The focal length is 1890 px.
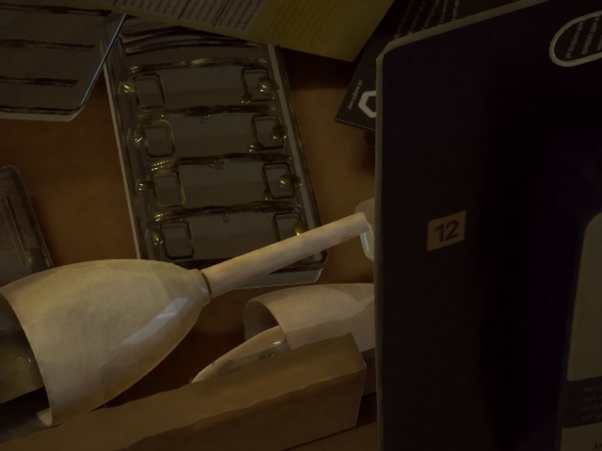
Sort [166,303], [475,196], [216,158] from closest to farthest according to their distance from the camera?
[475,196] < [166,303] < [216,158]

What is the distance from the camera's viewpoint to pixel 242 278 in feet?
1.550

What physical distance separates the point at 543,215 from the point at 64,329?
0.541ft

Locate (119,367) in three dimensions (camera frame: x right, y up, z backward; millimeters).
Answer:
(-43, -34, -451)

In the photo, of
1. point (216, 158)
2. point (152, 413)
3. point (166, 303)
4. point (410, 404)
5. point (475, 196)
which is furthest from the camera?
point (216, 158)

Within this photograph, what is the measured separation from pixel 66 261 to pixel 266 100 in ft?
0.226

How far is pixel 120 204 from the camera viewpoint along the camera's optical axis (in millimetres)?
515

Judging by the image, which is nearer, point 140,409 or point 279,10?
point 140,409

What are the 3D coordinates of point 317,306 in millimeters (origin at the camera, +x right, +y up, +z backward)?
(4, -20, -468)

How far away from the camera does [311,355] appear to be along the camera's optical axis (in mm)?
394

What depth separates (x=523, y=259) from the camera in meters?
0.326

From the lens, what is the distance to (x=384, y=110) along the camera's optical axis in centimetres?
28.6

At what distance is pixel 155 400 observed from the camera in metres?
0.386

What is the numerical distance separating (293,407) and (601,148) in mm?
117

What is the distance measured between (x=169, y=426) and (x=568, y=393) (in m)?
0.093

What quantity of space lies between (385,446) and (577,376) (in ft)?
0.146

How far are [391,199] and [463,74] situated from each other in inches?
1.01

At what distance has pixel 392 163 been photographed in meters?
0.296

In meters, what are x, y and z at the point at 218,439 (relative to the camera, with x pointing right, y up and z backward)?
(-0.017, -0.045, -0.394)

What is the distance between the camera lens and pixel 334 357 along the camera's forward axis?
0.394m

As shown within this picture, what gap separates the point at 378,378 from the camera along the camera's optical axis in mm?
338

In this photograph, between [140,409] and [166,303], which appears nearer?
[140,409]

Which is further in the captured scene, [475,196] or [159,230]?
[159,230]
